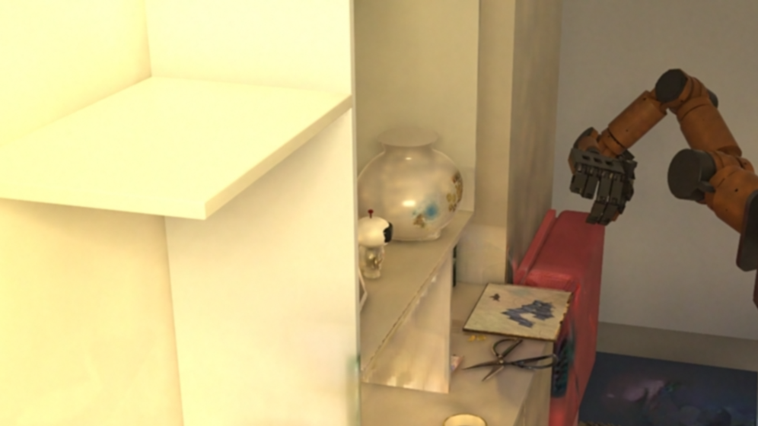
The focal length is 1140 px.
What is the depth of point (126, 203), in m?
1.068
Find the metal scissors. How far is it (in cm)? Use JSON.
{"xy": [499, 367], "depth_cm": 230.2}
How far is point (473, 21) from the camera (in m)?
2.082
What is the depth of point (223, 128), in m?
1.270
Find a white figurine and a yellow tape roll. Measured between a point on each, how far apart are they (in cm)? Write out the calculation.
White figurine: at (377, 234), depth ~ 187.2 cm
Yellow tape roll: at (454, 421), depth ~ 208.4 cm
Gap in the image plane ~ 35.1 cm
Depth gap = 208.4 - 187.2 = 21.2 cm
Distance = sqrt(gap in the image plane**2 + depth gap**2) = sqrt(35.1**2 + 21.2**2) = 41.0 cm
